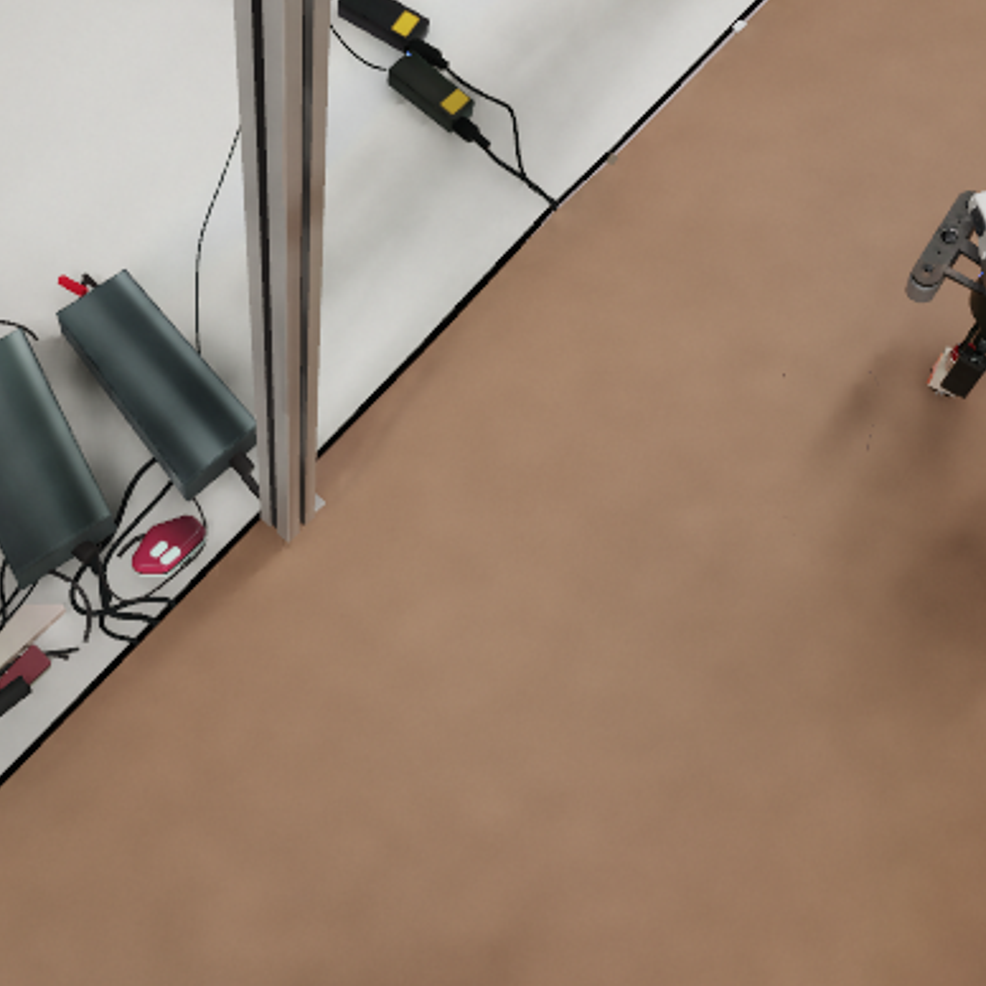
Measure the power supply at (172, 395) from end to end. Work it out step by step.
Actual size ~ 23.6 cm
Edges: (92, 289), (227, 469)
Apparent size = sqrt((227 - 92)**2 + (469 - 289)**2) = 225 px
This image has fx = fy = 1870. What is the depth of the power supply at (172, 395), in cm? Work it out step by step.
Distance = focal length * actual size / apparent size = 1870 * 23.6 / 225 = 196.1 cm
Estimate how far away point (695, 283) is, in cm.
201.9
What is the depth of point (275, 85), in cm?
108.2
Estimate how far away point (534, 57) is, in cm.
213.6
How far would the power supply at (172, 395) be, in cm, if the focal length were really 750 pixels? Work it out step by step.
Distance = focal length * actual size / apparent size = 750 * 23.6 / 225 = 78.7 cm
